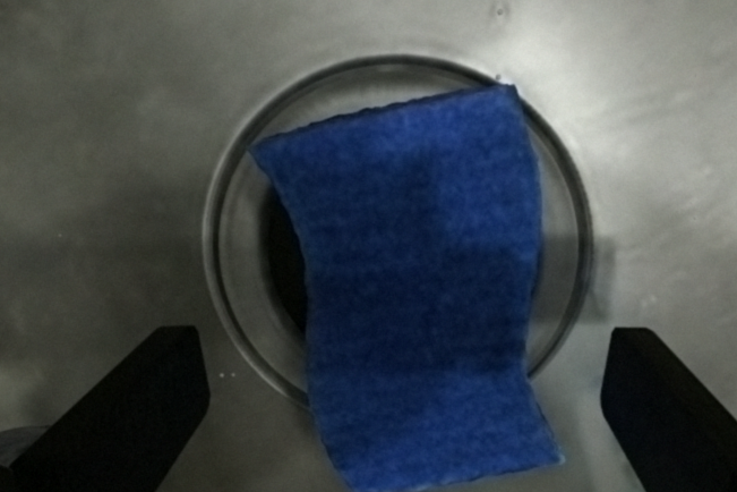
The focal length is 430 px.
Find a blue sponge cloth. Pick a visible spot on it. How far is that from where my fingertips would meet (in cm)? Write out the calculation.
Where the fingertips would meet: at (405, 332), depth: about 10.6 cm
Blue sponge cloth: at (376, 252), depth: about 11.3 cm
Forward = object depth - fingertip depth = 11.3 - 10.6 = 0.7 cm
Right of the fingertips: about -0.8 cm
Down from the fingertips: about -1.9 cm
Straight-line distance = sqrt(forward^2 + right^2 + down^2) = sqrt(0.7^2 + (-0.8)^2 + (-1.9)^2) = 2.2 cm
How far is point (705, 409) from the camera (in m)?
0.06
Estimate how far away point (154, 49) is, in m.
0.12
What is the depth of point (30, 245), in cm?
12.9
